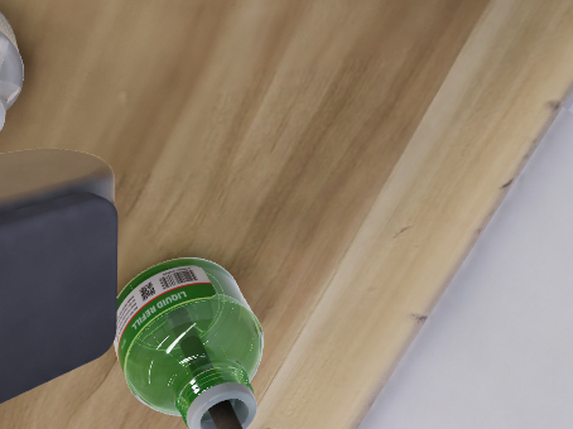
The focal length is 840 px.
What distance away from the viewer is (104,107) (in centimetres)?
24.1

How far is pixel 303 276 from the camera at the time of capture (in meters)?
0.305

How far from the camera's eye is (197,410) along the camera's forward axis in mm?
243

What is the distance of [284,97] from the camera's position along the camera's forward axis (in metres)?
0.261

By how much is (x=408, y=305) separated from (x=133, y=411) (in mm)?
114

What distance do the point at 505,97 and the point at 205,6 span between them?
0.118m

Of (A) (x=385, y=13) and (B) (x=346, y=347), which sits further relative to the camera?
(B) (x=346, y=347)

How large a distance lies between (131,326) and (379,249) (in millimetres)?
99

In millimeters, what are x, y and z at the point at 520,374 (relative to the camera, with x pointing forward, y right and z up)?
(305, 87, -59)

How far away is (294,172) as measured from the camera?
0.913 feet

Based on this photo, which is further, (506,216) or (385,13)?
(506,216)

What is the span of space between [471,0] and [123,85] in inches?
4.48

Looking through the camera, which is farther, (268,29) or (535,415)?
(535,415)

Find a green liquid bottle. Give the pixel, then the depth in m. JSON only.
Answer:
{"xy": [172, 324], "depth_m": 0.254}

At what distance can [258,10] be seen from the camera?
242 millimetres

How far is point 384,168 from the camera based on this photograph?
11.51 inches

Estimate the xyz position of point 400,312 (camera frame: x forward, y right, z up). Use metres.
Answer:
(0.337, 0.046, -0.040)

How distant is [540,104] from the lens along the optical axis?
0.304m
